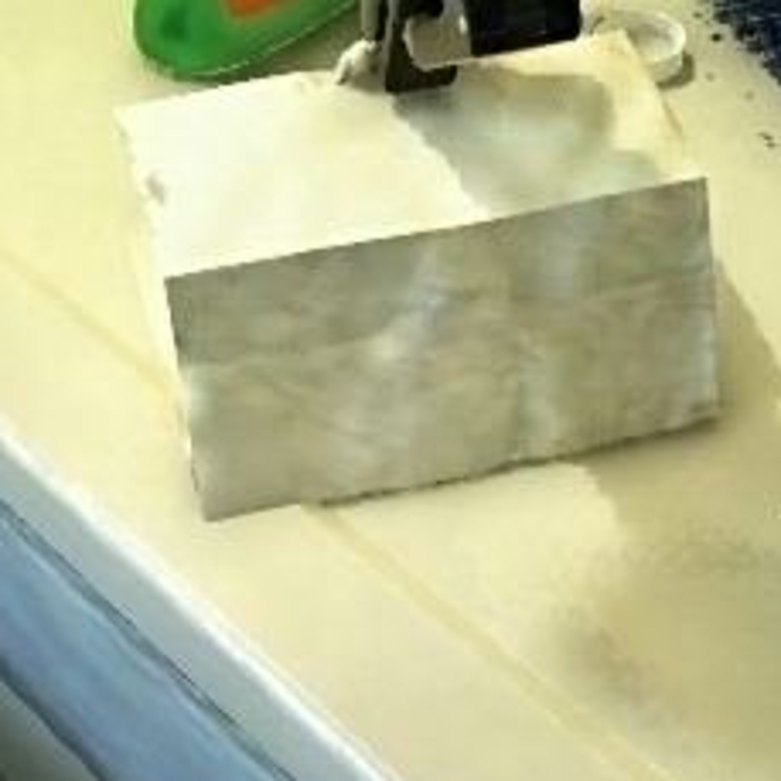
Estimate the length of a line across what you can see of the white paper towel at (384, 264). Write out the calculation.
Actual size ≈ 17.1 cm
Edges: (150, 317), (709, 193)
Apparent size = √((709 − 150)² + (317 − 193)²) = 573 px
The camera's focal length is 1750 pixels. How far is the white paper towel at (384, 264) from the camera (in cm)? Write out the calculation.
Distance from the camera = focal length × actual size ÷ apparent size = 1750 × 17.1 ÷ 573 = 52.2 cm
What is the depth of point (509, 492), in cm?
48.3
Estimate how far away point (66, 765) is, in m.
0.621
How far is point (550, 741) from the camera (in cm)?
42.2
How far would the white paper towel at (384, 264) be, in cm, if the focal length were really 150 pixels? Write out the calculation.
Distance from the camera = focal length × actual size ÷ apparent size = 150 × 17.1 ÷ 573 = 4.5 cm
